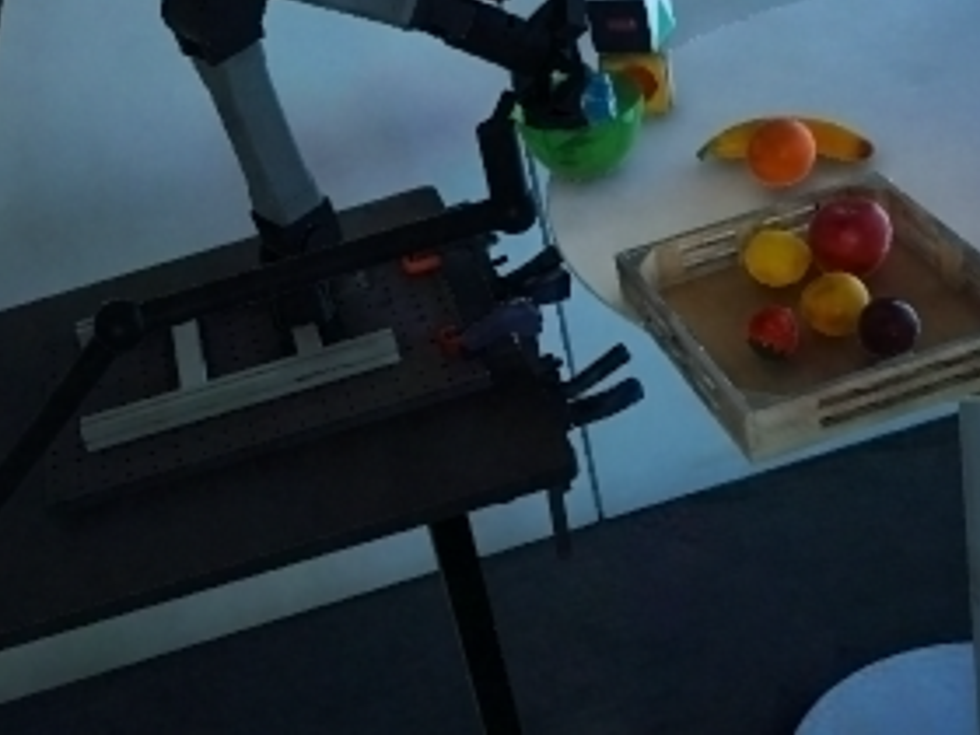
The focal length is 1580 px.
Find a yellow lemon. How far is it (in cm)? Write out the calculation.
Position in the image: (768, 267)
Opposite edges: (745, 259), (812, 259)
Size in the image = 812 − 745 = 67 px
Actual size ≈ 6.1 cm
Depth = focal length × actual size / size in the image = 1580 × 6.1 / 67 = 143.9 cm
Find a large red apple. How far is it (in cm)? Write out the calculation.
Position in the image: (838, 243)
Opposite edges: (808, 239), (891, 239)
Size in the image = 891 − 808 = 83 px
Actual size ≈ 7.4 cm
Depth = focal length × actual size / size in the image = 1580 × 7.4 / 83 = 140.9 cm
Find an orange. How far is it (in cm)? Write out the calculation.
Position in the image: (771, 159)
Opposite edges: (745, 152), (814, 152)
Size in the image = 814 − 745 = 69 px
Actual size ≈ 7.0 cm
Depth = focal length × actual size / size in the image = 1580 × 7.0 / 69 = 160.3 cm
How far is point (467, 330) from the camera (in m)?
1.572
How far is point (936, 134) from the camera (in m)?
1.728
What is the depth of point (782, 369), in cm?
143.1
